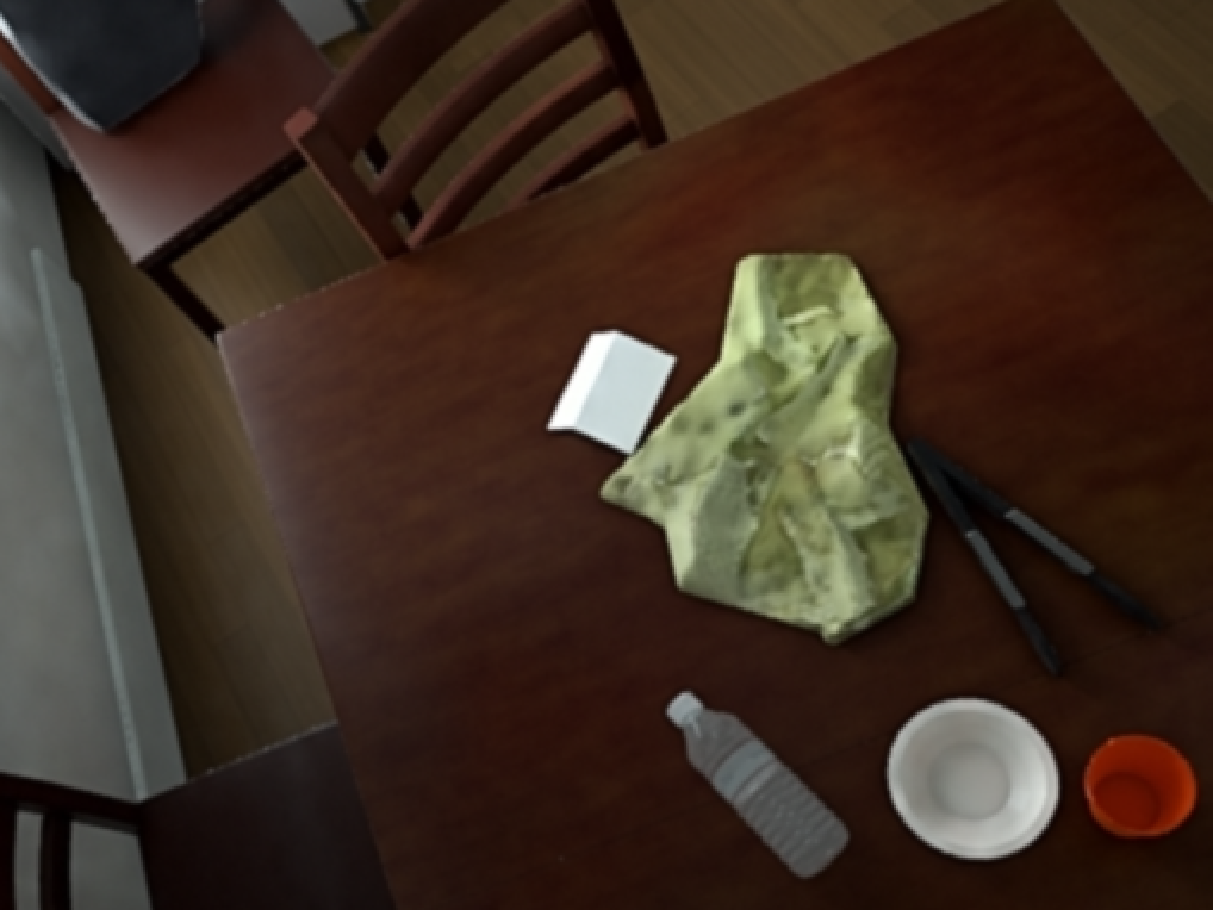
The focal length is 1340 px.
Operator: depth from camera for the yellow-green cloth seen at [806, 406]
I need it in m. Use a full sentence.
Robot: The distance between the camera and the yellow-green cloth seen at [806, 406] comes out to 1.375 m.
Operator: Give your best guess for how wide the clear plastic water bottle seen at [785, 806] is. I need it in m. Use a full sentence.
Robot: From the image, the width of the clear plastic water bottle seen at [785, 806] is estimated at 0.057 m.
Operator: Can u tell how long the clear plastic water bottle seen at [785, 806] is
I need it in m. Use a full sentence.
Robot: The longest visible dimension of the clear plastic water bottle seen at [785, 806] is 0.176 m.
